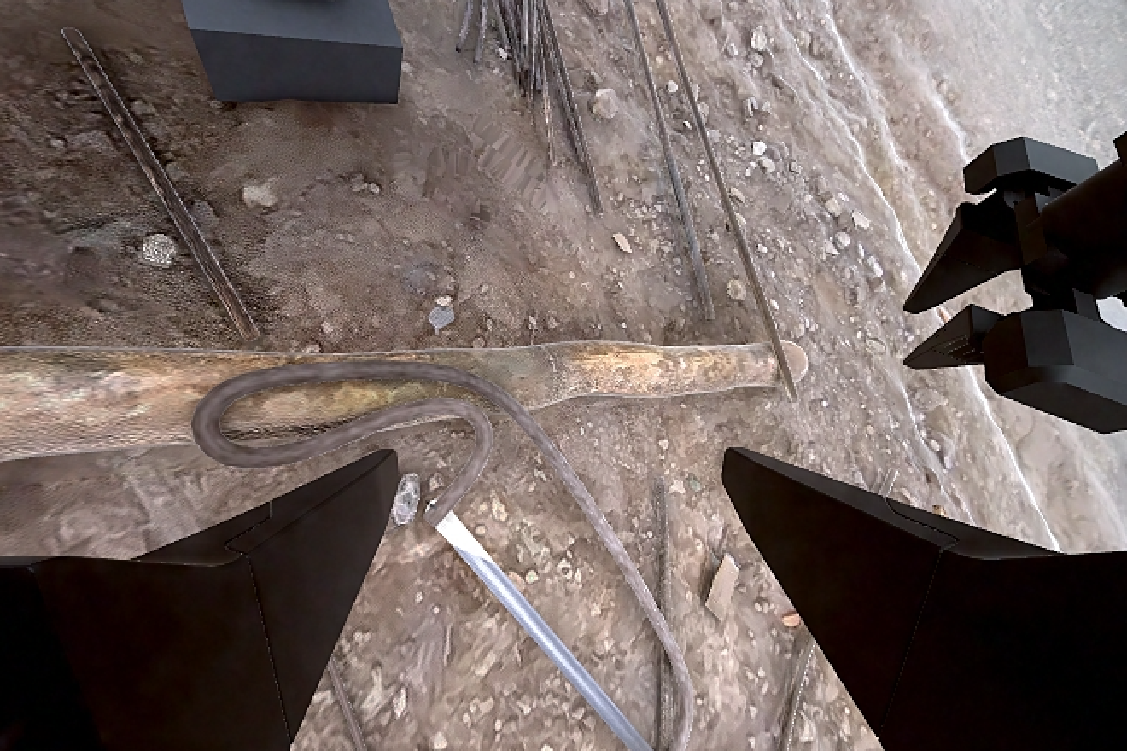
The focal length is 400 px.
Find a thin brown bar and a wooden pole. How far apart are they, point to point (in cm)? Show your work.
Thin brown bar: at (94, 75), depth ~ 29.2 cm
Wooden pole: at (139, 407), depth ~ 17.6 cm
Difference in the image plane ~ 26.8 cm
Depth difference = 29.2 - 17.6 = 11.6 cm
Straight-line distance = sqrt(difference in the image plane**2 + depth difference**2) = sqrt(26.8**2 + 11.6**2) = 29.2 cm
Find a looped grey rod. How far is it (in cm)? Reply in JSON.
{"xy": [386, 419], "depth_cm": 22.2}
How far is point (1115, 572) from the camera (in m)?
0.041
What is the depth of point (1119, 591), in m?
0.041
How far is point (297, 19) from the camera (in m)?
0.295
